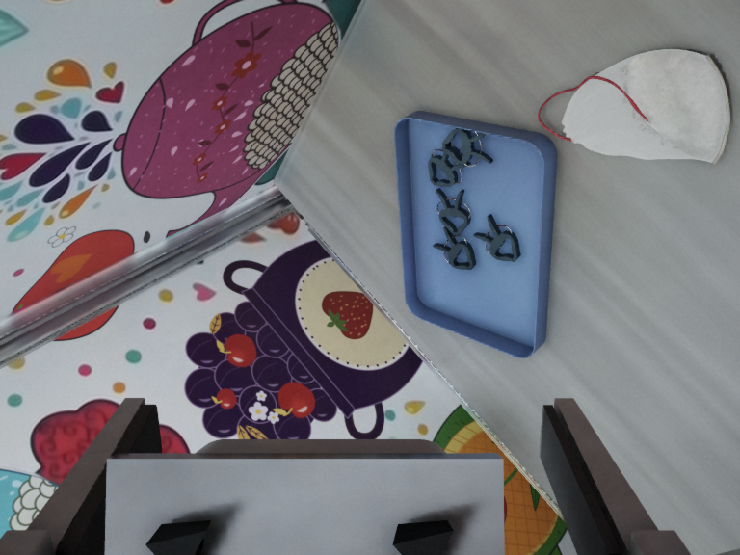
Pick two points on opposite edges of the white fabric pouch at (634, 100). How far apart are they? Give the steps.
Real size ~ 9.0 cm
Edges: (631, 156), (637, 55)
Size in the image = sqrt((637 - 631)**2 + (156 - 55)**2) = 101 px
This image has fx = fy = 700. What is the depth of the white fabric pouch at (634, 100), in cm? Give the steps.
Distance = focal length * real size / size in the image = 700 * 9.0 / 101 = 62.4 cm
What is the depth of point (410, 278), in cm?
90.0
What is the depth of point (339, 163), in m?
0.91
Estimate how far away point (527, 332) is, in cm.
82.9
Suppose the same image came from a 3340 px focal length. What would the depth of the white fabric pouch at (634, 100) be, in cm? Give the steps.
Distance = focal length * real size / size in the image = 3340 * 9.0 / 101 = 297.6 cm
